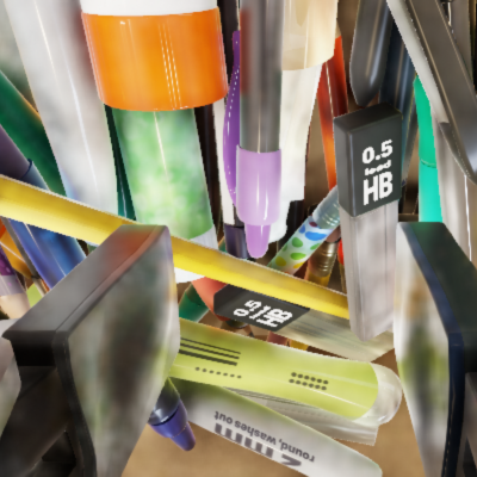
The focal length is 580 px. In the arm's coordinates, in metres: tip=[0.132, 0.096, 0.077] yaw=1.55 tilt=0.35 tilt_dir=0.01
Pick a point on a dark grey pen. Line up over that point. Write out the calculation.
Dark grey pen: pixel (431, 44)
Where the gripper would land: (297, 127)
Gap right in the picture ≈ 0.024 m
Gap up in the picture ≈ 0.026 m
Picture right, in the arm's axes = (cos(yaw), sin(yaw)) = (cos(1.55), sin(1.55)) = (0.021, 1.000)
Picture up, in the arm's axes = (-sin(yaw), cos(yaw)) = (-1.000, 0.021)
Move = gap right · picture right + gap up · picture up = 0.024 · (0.021, 1.000) + 0.026 · (-1.000, 0.021) = (-0.025, 0.025) m
Target = tip + move = (0.132, 0.096) + (-0.025, 0.025) = (0.107, 0.121) m
Length of the move = √((-0.025)² + 0.025²) = 0.035 m
Lined up before the move (within 0.02 m)? 0.035 ≥ 0.02, so no
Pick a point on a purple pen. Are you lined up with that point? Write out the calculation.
Purple pen: pixel (262, 57)
Where the gripper would land: (297, 127)
Gap right in the picture ≈ -0.006 m
Gap up in the picture ≈ 0.020 m
Picture right, in the arm's axes = (cos(yaw), sin(yaw)) = (cos(1.55), sin(1.55)) = (0.021, 1.000)
Picture up, in the arm's axes = (-sin(yaw), cos(yaw)) = (-1.000, 0.021)
Move = gap right · picture right + gap up · picture up = -0.006 · (0.021, 1.000) + 0.020 · (-1.000, 0.021) = (-0.020, -0.006) m
Target = tip + move = (0.132, 0.096) + (-0.020, -0.006) = (0.112, 0.090) m
Length of the move = √((-0.020)² + (-0.006)²) = 0.021 m
Lined up (within 0.02 m)? 0.021 ≥ 0.02, so no
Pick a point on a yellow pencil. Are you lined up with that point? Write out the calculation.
Yellow pencil: pixel (8, 199)
Where the gripper would land: (297, 127)
Gap right in the picture ≈ -0.052 m
Gap up in the picture ≈ 0.003 m
Picture right, in the arm's axes = (cos(yaw), sin(yaw)) = (cos(1.55), sin(1.55)) = (0.021, 1.000)
Picture up, in the arm's axes = (-sin(yaw), cos(yaw)) = (-1.000, 0.021)
Move = gap right · picture right + gap up · picture up = -0.052 · (0.021, 1.000) + 0.003 · (-1.000, 0.021) = (-0.004, -0.052) m
Target = tip + move = (0.132, 0.096) + (-0.004, -0.052) = (0.128, 0.044) m
Length of the move = √((-0.004)² + (-0.052)²) = 0.052 m
Lined up (within 0.02 m)? 0.052 ≥ 0.02, so no
